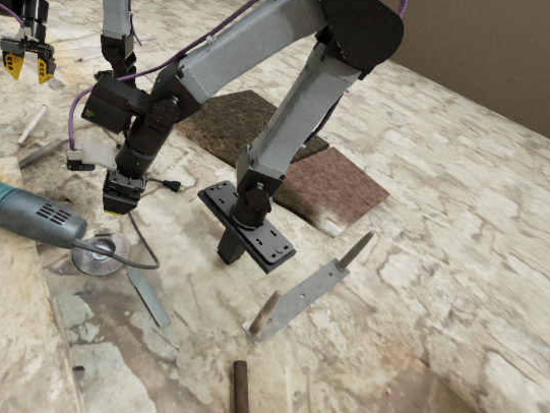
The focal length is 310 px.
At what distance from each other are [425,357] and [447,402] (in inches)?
2.88

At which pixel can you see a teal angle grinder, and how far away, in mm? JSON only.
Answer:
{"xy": [45, 226], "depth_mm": 371}

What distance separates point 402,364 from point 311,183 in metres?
0.478

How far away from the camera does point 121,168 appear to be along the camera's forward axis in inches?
17.89

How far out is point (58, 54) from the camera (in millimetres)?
983

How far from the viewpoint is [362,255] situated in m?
0.879

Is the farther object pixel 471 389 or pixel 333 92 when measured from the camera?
pixel 471 389

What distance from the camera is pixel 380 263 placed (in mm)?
885

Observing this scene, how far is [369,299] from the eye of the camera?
2.585ft

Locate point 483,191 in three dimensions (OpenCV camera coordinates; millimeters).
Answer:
(732, -77, 1380)

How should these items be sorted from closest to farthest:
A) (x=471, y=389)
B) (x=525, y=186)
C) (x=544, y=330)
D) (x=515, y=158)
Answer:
1. (x=471, y=389)
2. (x=544, y=330)
3. (x=525, y=186)
4. (x=515, y=158)

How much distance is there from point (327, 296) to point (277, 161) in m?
0.379

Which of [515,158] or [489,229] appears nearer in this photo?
[489,229]

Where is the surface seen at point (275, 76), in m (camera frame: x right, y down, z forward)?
(-0.025, -0.652, 1.519)

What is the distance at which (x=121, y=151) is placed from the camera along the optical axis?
44.6cm

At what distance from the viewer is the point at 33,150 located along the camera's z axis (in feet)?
2.186

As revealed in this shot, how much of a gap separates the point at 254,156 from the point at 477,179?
4.053ft

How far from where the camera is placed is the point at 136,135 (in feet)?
1.380

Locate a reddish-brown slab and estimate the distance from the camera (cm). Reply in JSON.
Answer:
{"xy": [341, 197], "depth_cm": 98.6}
